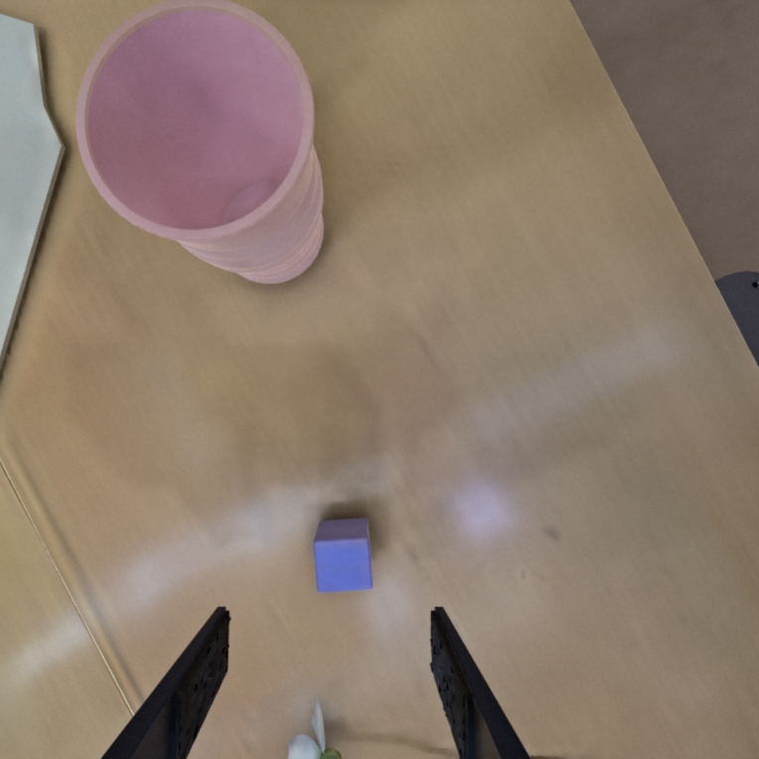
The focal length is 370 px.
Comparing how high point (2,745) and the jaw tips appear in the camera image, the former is lower.
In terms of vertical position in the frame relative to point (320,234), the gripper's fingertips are further down.
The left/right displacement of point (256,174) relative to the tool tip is 44 millimeters to the left.
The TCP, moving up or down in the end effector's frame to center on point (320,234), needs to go 199 millimeters up.
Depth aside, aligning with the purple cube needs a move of 6 millimeters to the right and 20 millimeters up.
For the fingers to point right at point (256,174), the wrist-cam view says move up.
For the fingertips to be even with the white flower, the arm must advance 56 millimeters.
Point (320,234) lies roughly 202 millimeters from the fingertips.
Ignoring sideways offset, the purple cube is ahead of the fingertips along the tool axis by 33 millimeters.
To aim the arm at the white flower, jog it 17 millimeters to the left and 87 millimeters down.
